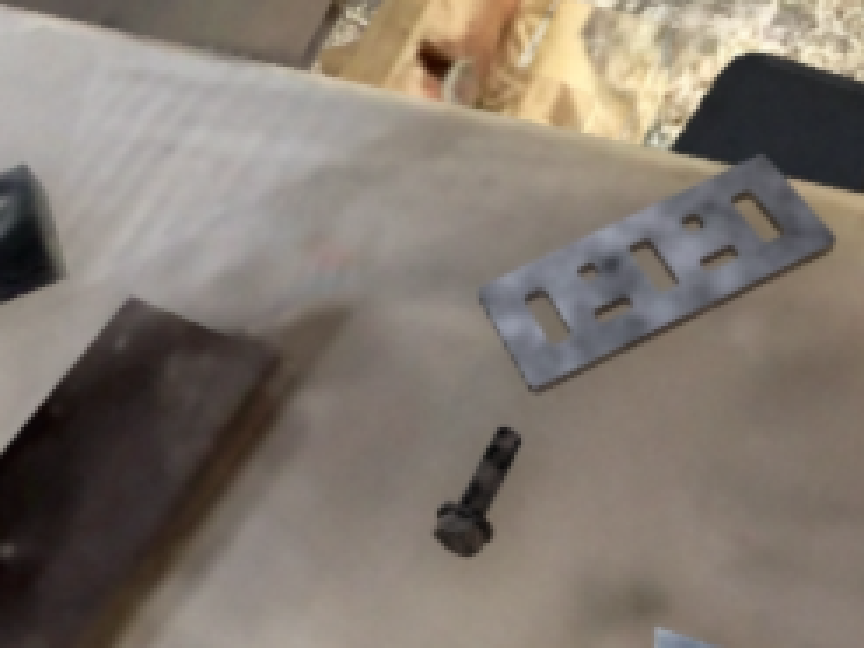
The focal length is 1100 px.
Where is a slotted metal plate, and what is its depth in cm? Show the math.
Pixel: (708, 243)
Edges: (503, 343), (800, 198)
Size in pixels = sqrt((800 - 503)^2 + (343 - 198)^2) = 331 px
True size: about 6.8 cm
Depth = focal length * true size / size in pixels = 1100 * 6.8 / 331 = 22.6 cm
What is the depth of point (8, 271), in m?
0.24
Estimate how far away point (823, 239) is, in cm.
21.9
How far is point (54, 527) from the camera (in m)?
0.21
